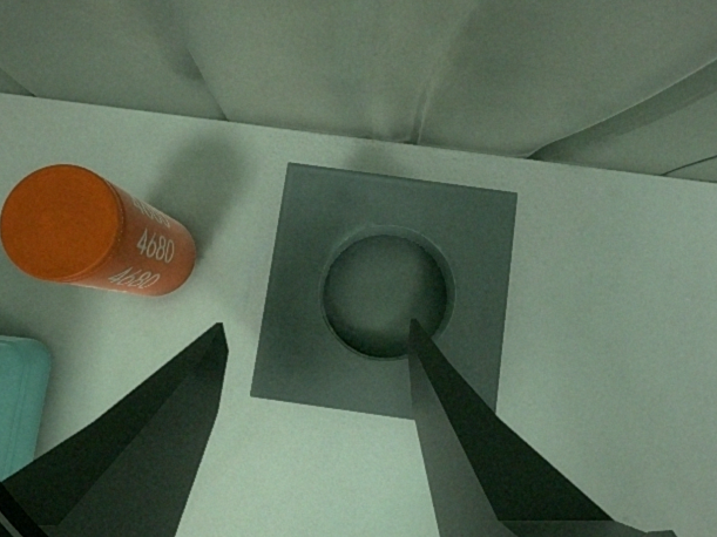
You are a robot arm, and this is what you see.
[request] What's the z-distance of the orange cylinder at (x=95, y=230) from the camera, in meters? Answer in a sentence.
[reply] Relative to the camera, the orange cylinder at (x=95, y=230) sits at a depth of 0.164 meters.
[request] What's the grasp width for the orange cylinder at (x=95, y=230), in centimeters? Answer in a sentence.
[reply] The estimated width of the orange cylinder at (x=95, y=230) is 4.5 centimeters.
